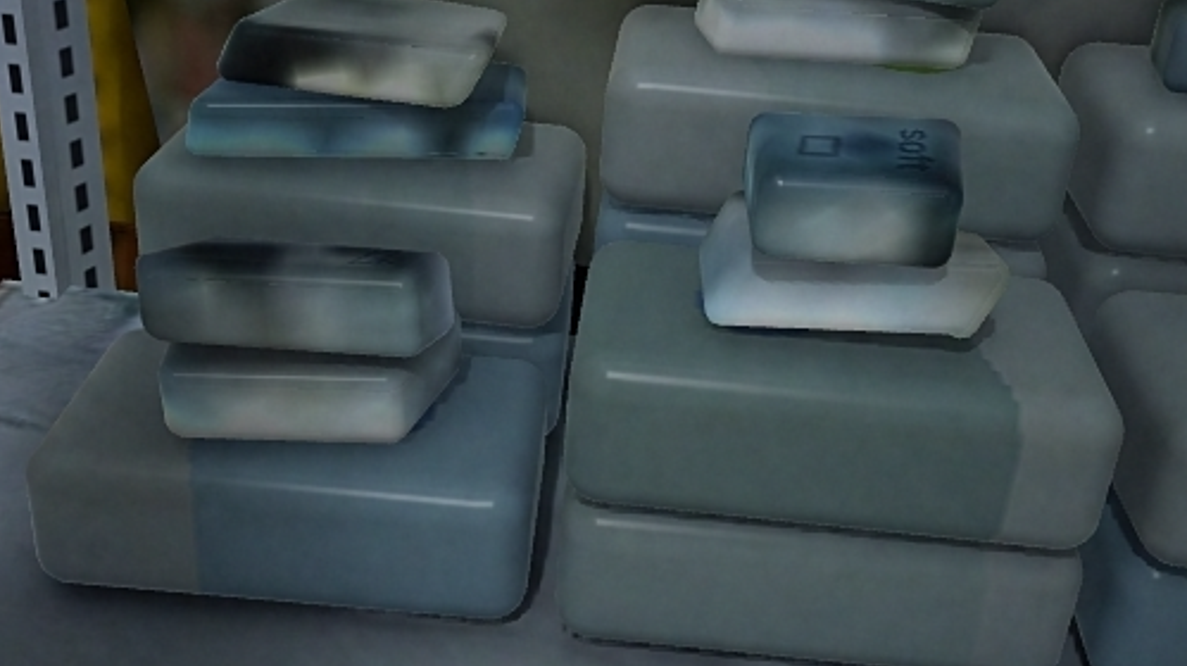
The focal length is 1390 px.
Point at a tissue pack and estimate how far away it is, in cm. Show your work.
Position in the image: (826, 10)
Endpoints: (697, 9), (970, 48)
Size in pixels = √((970 − 697)² + (48 − 9)²) = 276 px
Physical size ≈ 9.5 cm
Distance = focal length × physical size ÷ size in pixels = 1390 × 9.5 ÷ 276 = 47.8 cm
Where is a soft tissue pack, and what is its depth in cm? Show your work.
Position in the image: (828, 165)
Endpoints: (745, 186), (963, 194)
Size in pixels = √((963 − 745)² + (194 − 186)²) = 218 px
Physical size ≈ 6.2 cm
Distance = focal length × physical size ÷ size in pixels = 1390 × 6.2 ÷ 218 = 39.5 cm
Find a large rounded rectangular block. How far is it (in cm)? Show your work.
Position in the image: (236, 498)
Endpoints: (35, 448), (539, 492)
Size in pixels = √((539 − 35)² + (492 − 448)²) = 506 px
Physical size ≈ 15.7 cm
Distance = focal length × physical size ÷ size in pixels = 1390 × 15.7 ÷ 506 = 43.1 cm
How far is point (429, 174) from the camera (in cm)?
50.9
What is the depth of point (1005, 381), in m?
0.399
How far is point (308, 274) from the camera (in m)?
0.429
